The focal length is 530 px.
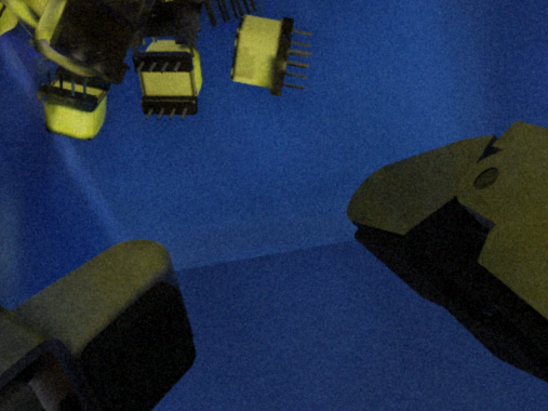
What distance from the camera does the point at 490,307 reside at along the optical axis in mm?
88

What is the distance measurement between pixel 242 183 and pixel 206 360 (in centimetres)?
6.7

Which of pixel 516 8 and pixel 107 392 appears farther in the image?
pixel 516 8

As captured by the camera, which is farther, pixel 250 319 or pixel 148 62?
pixel 250 319

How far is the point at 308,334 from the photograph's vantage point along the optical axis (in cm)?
19.2

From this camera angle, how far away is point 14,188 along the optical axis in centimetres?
16.5

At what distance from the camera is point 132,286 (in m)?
0.10

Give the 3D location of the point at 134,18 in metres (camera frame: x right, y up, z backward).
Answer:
(-0.032, 0.042, -0.121)

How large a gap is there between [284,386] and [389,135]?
3.68 inches

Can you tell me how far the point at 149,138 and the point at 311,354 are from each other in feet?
0.32

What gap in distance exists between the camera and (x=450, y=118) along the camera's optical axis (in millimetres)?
180

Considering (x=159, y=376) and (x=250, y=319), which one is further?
(x=250, y=319)

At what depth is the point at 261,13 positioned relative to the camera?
6.41 inches

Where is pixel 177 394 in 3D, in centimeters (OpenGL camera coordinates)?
(-3.5, -6.8, -19.2)

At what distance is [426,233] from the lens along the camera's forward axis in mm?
81

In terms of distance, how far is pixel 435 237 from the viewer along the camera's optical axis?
0.08 m

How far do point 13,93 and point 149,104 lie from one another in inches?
1.77

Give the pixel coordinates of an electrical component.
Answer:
(251, 54)
